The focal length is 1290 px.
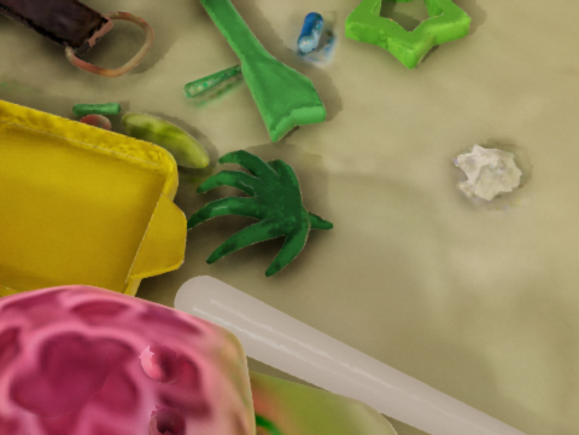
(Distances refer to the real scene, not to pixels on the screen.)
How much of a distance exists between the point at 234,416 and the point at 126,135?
15.0 cm

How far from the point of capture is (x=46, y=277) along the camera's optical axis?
0.430 meters

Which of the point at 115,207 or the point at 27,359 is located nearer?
the point at 27,359

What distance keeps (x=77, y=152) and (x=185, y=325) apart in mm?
134

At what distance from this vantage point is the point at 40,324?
342 millimetres

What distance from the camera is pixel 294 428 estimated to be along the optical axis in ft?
1.186

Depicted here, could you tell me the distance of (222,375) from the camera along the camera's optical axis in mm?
339

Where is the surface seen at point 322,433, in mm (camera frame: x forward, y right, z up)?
(361, 9, -60)

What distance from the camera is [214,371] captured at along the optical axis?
338mm

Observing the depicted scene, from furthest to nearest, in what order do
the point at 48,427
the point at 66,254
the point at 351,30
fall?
1. the point at 351,30
2. the point at 66,254
3. the point at 48,427

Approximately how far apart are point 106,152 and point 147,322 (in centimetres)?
12.9

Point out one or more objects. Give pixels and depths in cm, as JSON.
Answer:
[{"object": "green toy palm leaf", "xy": [281, 195], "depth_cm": 44.2}, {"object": "dark brown strap", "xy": [65, 27], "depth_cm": 49.0}, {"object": "small green cylinder", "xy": [104, 108], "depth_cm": 47.4}, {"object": "green star ring", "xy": [414, 42], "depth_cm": 48.8}, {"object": "white crumpled paper", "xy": [489, 179], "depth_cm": 45.3}]

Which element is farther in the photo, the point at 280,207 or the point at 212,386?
the point at 280,207

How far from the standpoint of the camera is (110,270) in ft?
1.418

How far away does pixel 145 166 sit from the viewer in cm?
45.7

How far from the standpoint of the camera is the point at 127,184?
0.453 meters

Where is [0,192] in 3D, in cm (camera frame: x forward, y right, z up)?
(45.0, -10.1, 0.9)

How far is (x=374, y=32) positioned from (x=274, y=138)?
0.063 meters
